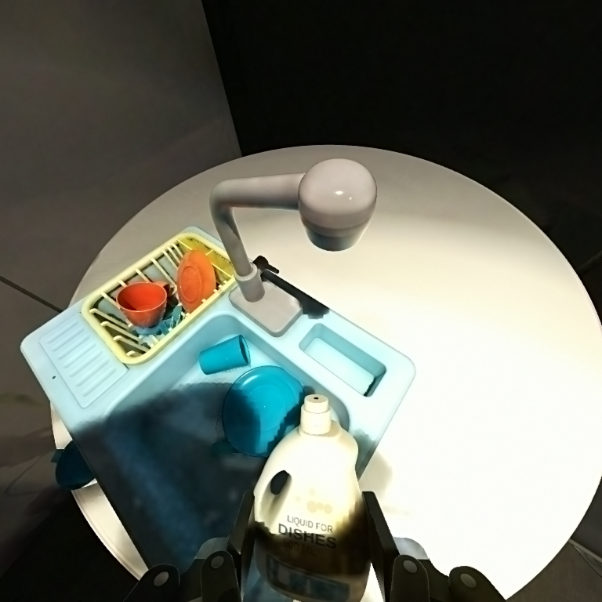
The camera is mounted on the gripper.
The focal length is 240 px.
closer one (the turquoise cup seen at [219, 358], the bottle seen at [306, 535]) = the bottle
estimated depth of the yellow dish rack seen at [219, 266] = 375 millimetres
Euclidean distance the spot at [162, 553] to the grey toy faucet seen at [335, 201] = 273 millimetres
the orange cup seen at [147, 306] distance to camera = 361 millimetres
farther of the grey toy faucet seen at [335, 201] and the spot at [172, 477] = the spot at [172, 477]
